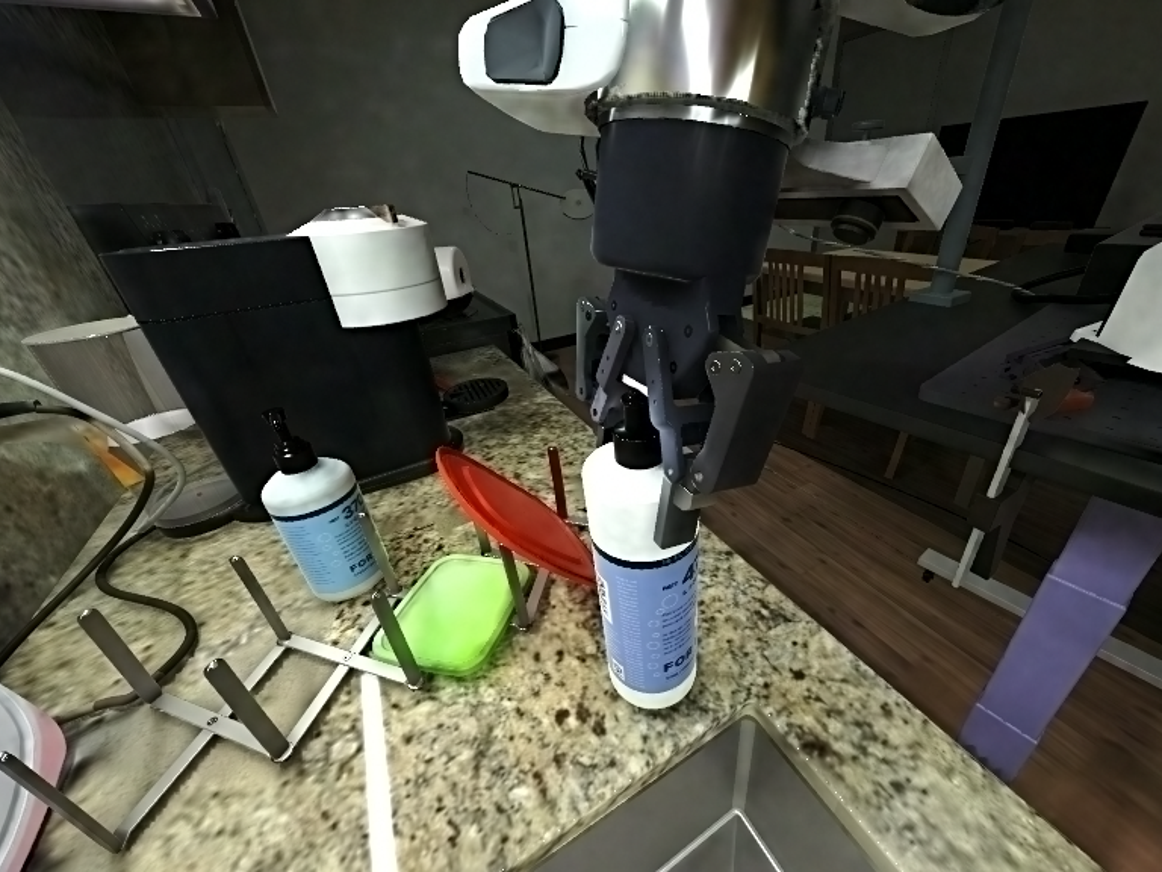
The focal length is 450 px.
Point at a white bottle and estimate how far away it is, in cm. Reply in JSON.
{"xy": [619, 495], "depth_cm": 21.4}
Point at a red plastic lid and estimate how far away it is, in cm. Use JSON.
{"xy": [481, 498], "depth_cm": 34.1}
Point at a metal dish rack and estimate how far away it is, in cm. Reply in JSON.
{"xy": [270, 742], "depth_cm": 28.5}
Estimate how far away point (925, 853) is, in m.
0.238
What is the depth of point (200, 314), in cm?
43.5
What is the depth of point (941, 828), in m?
0.246
